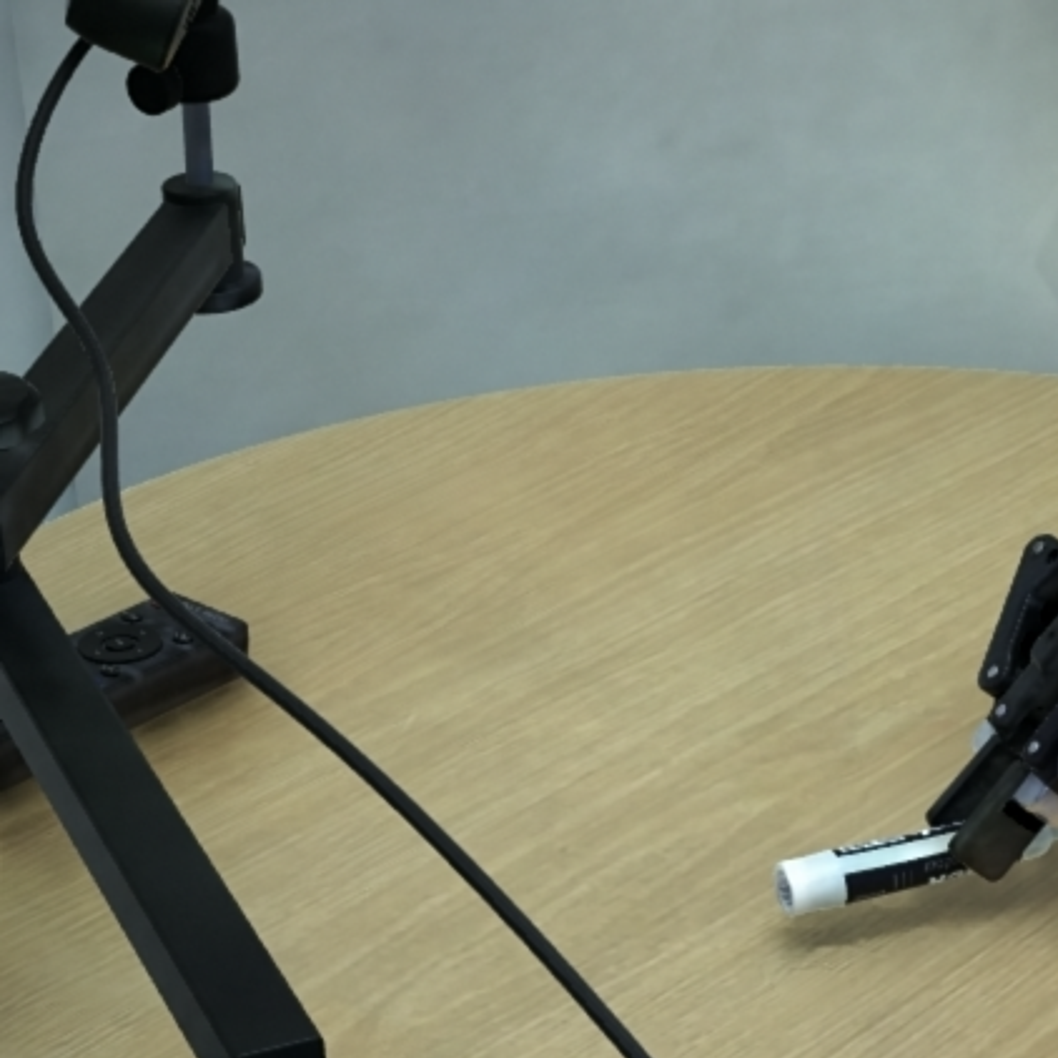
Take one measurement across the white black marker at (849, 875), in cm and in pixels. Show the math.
Actual size ≈ 5.8 cm
Opposite edges: (775, 891), (950, 854)
Size in pixels = √((950 − 775)² + (891 − 854)²) = 179 px
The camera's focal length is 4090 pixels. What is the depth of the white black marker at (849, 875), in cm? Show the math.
Distance = focal length × actual size / size in pixels = 4090 × 5.8 / 179 = 132.5 cm
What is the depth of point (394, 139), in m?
1.930
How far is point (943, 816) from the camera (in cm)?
134.7
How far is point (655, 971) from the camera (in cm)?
132.9
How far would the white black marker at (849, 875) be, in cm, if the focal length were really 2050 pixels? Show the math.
Distance = focal length × actual size / size in pixels = 2050 × 5.8 / 179 = 66.4 cm
